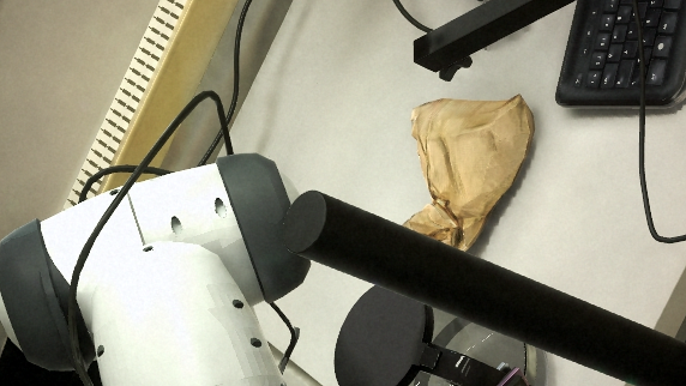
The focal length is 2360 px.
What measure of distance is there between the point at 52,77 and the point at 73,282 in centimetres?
112.3

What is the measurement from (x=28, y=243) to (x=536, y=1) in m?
0.455

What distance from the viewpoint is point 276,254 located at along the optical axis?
1.571 meters

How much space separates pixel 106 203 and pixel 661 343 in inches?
17.57

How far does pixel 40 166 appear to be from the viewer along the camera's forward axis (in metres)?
2.653

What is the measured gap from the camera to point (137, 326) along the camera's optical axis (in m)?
1.468

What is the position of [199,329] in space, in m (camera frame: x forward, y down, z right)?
(1.464, 0.084, -0.089)

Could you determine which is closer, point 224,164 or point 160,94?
point 224,164

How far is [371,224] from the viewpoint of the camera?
3.826ft

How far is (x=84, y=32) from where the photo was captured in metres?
2.626

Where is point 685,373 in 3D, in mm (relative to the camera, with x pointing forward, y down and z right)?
(1307, 100, 189)

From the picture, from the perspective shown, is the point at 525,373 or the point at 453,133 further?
the point at 453,133

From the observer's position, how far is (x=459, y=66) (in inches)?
74.17

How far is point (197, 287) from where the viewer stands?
1480mm

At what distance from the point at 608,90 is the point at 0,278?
2.715ft

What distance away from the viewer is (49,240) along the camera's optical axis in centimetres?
157.4

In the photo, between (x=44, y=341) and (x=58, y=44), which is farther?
(x=58, y=44)
